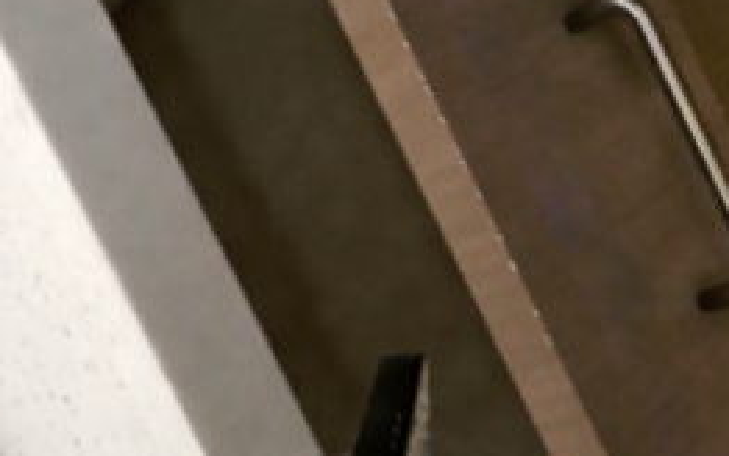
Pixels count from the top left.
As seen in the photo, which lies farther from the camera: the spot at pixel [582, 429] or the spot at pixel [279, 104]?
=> spot at pixel [279, 104]
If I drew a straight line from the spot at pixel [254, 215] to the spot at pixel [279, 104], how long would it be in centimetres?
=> 7.1
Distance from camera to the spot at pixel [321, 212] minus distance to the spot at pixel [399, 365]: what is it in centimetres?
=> 33.4
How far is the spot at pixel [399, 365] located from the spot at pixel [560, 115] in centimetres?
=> 15.4
